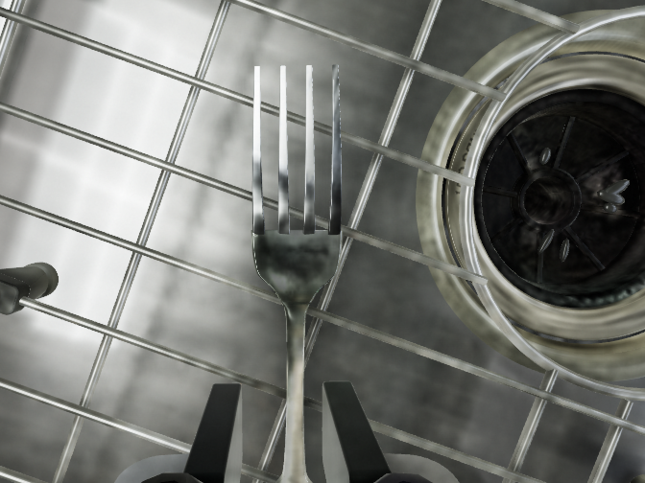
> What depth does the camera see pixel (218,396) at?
Approximately 96 millimetres.
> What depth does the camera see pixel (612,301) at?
Approximately 187 millimetres.
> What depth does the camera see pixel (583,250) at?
Approximately 204 millimetres.
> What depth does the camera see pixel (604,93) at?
Approximately 180 millimetres.
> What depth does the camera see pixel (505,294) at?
Approximately 177 millimetres.
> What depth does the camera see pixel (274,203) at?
Approximately 124 millimetres.
